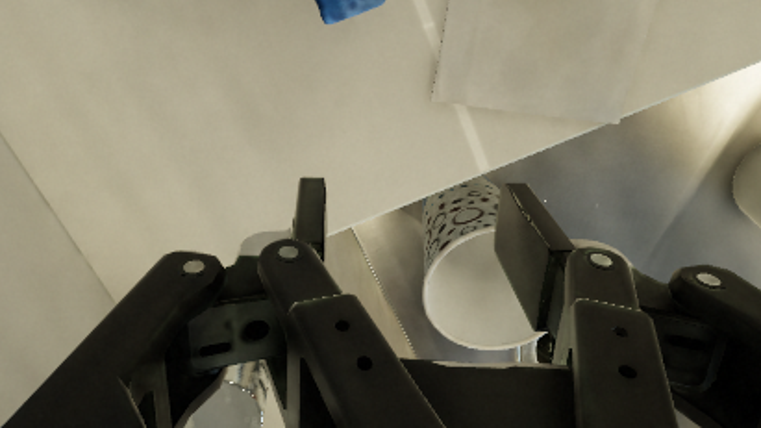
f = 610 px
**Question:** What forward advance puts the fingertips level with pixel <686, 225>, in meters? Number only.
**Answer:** 0.266

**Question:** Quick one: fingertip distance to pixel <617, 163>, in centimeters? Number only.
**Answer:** 34.2

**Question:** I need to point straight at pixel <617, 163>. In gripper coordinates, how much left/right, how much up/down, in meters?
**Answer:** right 0.195, down 0.097

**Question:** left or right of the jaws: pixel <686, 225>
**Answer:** right

